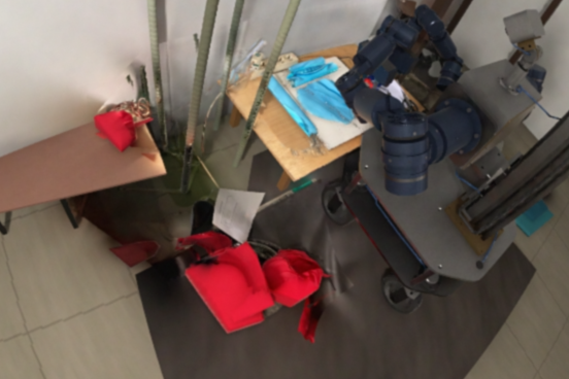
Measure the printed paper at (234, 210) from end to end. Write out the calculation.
Real span: about 14.9 cm
Edge pixels: (215, 203), (253, 218)
Span in the image = sqrt((253 - 215)^2 + (218 - 203)^2) = 41 px
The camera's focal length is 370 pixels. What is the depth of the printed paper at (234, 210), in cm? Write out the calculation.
Depth = focal length * real span / span in the image = 370 * 14.9 / 41 = 134.5 cm
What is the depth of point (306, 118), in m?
1.31
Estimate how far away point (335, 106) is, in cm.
141.6
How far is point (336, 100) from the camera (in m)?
1.43
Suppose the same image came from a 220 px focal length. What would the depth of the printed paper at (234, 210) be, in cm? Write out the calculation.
Depth = focal length * real span / span in the image = 220 * 14.9 / 41 = 80.0 cm
